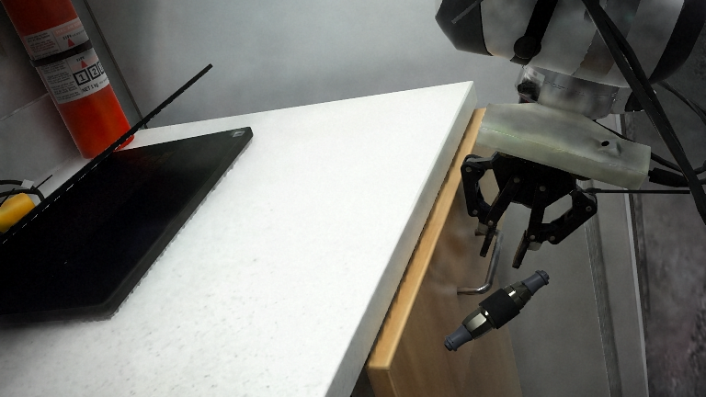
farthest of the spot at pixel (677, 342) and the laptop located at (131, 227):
The spot at pixel (677, 342)
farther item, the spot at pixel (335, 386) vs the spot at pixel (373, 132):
The spot at pixel (373, 132)
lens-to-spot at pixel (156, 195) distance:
702 mm
